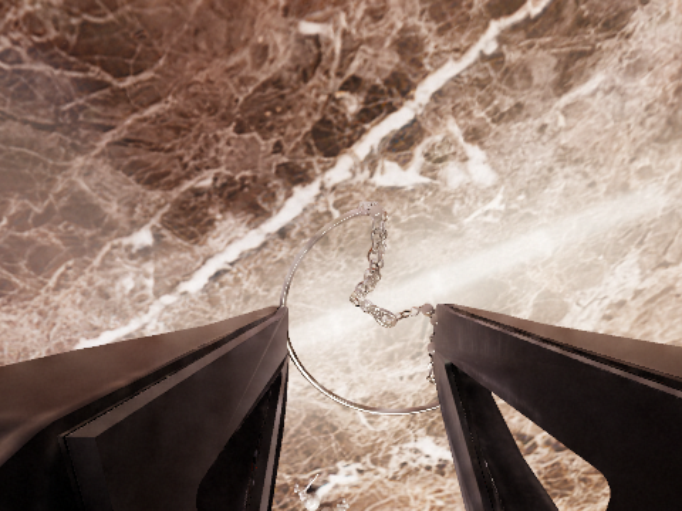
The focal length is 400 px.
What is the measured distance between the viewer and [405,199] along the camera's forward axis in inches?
5.81

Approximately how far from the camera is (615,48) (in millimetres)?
135

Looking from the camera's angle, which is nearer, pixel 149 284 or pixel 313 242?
pixel 313 242

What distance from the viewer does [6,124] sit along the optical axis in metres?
0.136

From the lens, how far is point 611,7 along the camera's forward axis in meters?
0.132

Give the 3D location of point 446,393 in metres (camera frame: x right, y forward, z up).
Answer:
(0.023, 0.088, -0.030)

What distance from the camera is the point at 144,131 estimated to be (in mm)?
138

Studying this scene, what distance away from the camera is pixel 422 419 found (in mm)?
176

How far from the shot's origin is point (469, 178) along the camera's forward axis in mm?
146

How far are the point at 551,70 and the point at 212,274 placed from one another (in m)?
0.140

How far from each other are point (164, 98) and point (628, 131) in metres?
0.162

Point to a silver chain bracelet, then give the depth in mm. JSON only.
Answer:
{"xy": [426, 311], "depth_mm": 94}

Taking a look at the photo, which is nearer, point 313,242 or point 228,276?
point 313,242

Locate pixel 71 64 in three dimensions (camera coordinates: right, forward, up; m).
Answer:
(-0.088, 0.131, 0.062)

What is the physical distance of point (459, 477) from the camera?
0.257 ft

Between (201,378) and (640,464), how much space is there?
40mm

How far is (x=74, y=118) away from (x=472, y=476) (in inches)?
6.15

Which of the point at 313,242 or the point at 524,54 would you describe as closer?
the point at 313,242
